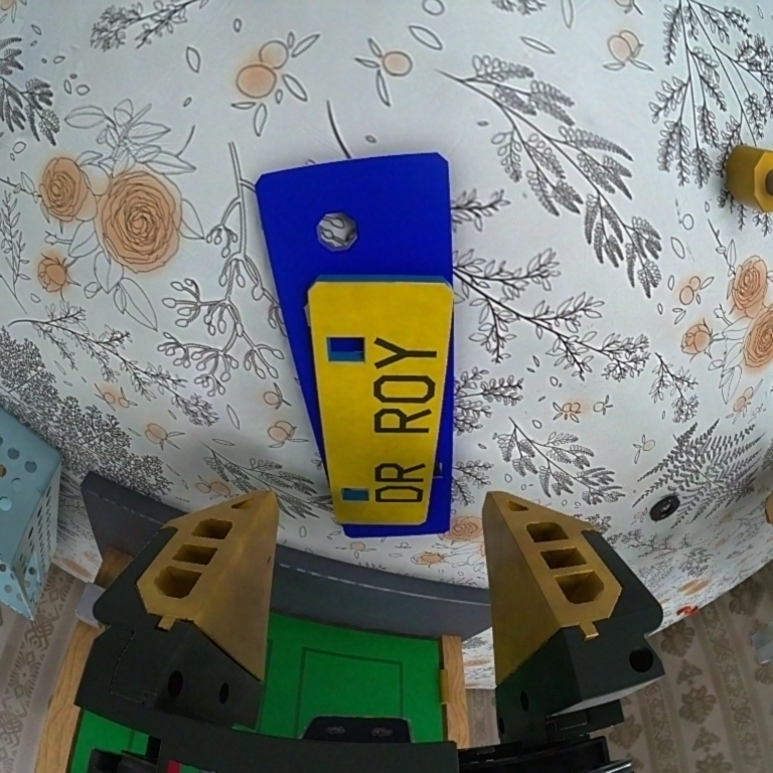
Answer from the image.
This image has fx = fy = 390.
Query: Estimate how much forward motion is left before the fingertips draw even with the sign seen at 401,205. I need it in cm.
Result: 4
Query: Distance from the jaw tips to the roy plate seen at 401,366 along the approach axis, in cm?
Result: 3
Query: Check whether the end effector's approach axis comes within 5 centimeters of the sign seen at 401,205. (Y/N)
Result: N
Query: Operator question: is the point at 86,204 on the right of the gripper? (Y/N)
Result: N
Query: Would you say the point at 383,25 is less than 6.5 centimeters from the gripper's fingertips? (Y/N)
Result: N
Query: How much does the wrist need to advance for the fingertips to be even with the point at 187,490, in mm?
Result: 49
